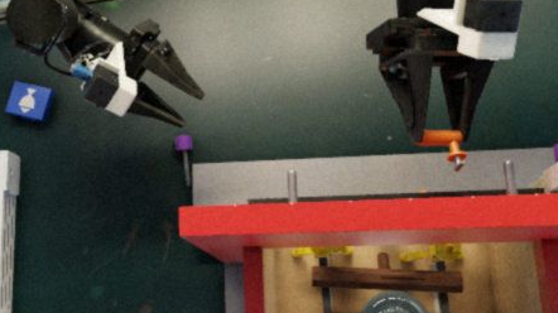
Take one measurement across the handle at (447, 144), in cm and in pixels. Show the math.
Actual size ≈ 3.8 cm
Edge pixels: (426, 130), (465, 156)
Size in pixels = √((465 − 426)² + (156 − 130)²) = 47 px
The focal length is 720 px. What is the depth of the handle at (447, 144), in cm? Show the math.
Depth = focal length × actual size ÷ size in pixels = 720 × 3.8 ÷ 47 = 58.2 cm
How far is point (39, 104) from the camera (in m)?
0.975
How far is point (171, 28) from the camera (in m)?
0.995
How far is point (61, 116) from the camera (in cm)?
98.8
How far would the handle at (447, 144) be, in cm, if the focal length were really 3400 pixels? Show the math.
Depth = focal length × actual size ÷ size in pixels = 3400 × 3.8 ÷ 47 = 274.9 cm
